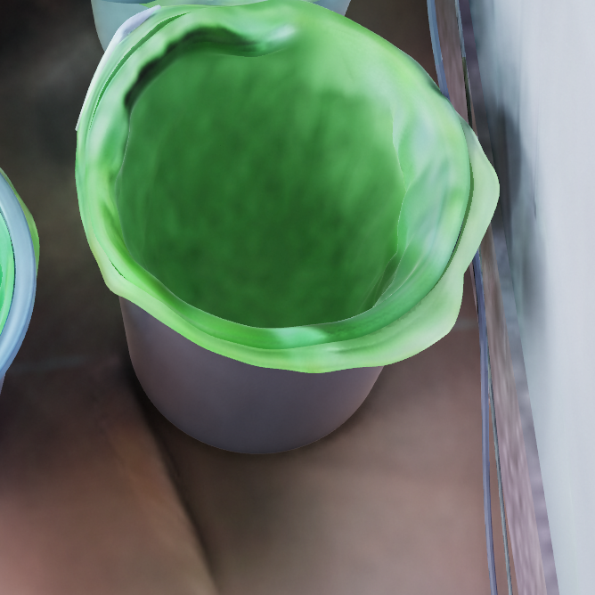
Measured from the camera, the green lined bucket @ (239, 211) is 2.8 m away.
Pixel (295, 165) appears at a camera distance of 2.7 m.
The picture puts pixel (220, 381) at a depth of 2.6 m.
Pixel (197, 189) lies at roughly 2.7 m from the camera.
